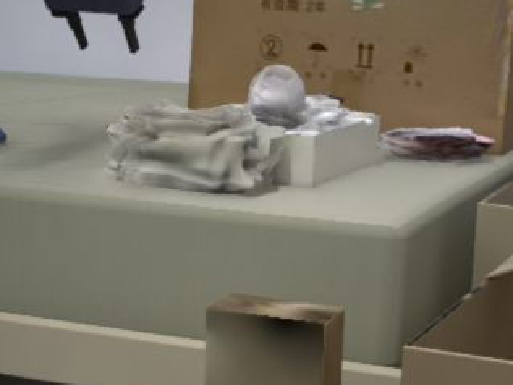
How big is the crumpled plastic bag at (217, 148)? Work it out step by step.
Physical span ~ 21.6 cm
Edges: (110, 138), (278, 155)
Span in the image = sqrt((278 - 110)**2 + (155 - 138)**2) = 169 px
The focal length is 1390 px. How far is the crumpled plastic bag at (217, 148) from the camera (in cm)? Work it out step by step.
Depth = focal length * physical span / span in the image = 1390 * 21.6 / 169 = 177.7 cm
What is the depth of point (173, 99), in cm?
265.5
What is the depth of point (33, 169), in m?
1.87
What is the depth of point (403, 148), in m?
2.05
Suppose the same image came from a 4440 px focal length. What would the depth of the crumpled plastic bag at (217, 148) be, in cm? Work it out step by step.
Depth = focal length * physical span / span in the image = 4440 * 21.6 / 169 = 567.5 cm
